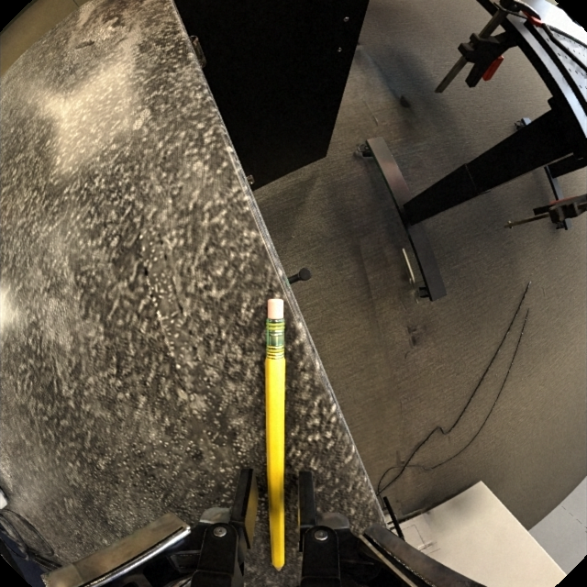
Q1. Which is nearer to the camera, would you say: pixel (544, 210) or the yellow pencil at (274, 357)?
A1. That's the yellow pencil at (274, 357).

Q2. Which is nearer to the camera, would you say: pixel (525, 140) or pixel (78, 151)?
A2. That's pixel (78, 151).

Q3. Which is nearer to the camera, would you say: pixel (371, 335) or pixel (252, 232)?
A3. That's pixel (252, 232).

Q4. Which is nearer to the camera, would you say: pixel (513, 462) or pixel (127, 460)?
A4. That's pixel (127, 460).

Q5. How far is pixel (127, 460) away from the yellow pencil at (274, 357)?
A5. 11.5 cm or so.

